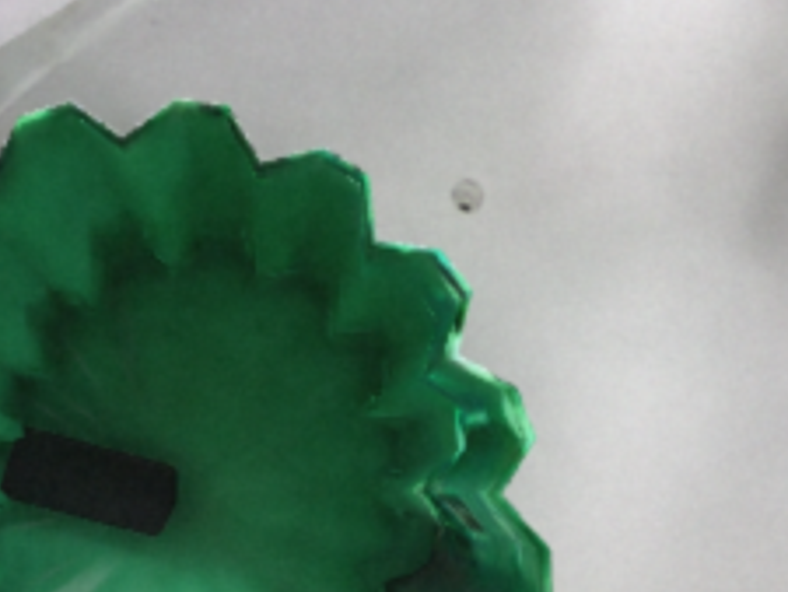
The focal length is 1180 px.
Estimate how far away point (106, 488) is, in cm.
30.4
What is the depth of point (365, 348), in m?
0.316
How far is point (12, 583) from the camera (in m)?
0.307
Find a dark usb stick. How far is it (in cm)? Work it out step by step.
Position in the image: (40, 460)
Edges: (7, 459), (174, 504)
Size in the image = √((174 - 7)² + (504 - 459)²) = 173 px
Physical size ≈ 4.5 cm
Depth = focal length × physical size / size in the image = 1180 × 4.5 / 173 = 30.7 cm
